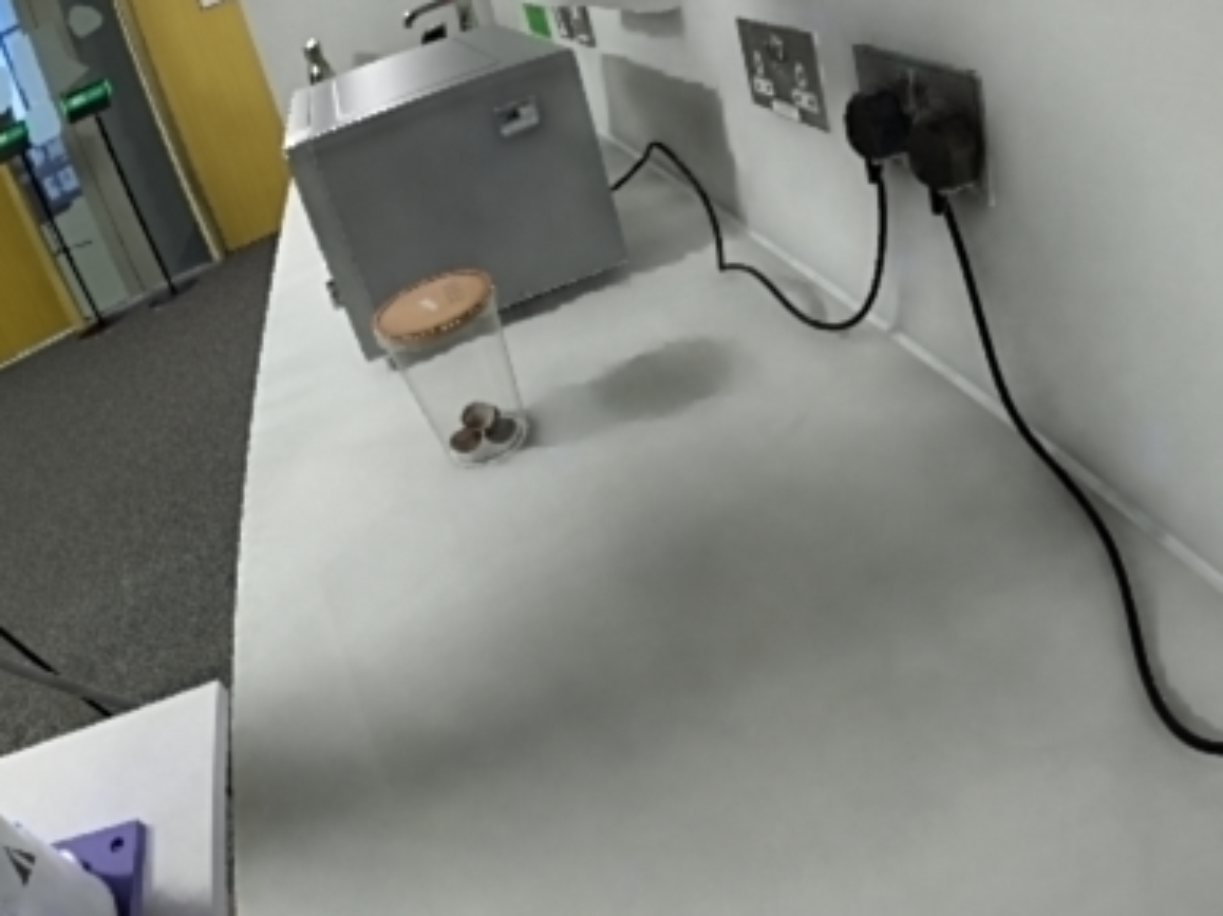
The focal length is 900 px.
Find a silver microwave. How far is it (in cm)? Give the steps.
Position in the image: (505, 153)
Opposite edges: (314, 231), (598, 137)
Apparent size = sqrt((598 - 314)^2 + (231 - 137)^2) = 299 px
Physical size ≈ 29.3 cm
Distance = focal length * physical size / apparent size = 900 * 29.3 / 299 = 88.2 cm
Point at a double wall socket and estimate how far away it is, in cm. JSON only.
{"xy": [945, 83], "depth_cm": 52.5}
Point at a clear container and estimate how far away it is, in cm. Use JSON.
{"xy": [480, 413], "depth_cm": 68.4}
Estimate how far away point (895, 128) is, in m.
0.590
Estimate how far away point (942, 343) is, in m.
0.671
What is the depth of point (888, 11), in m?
0.552
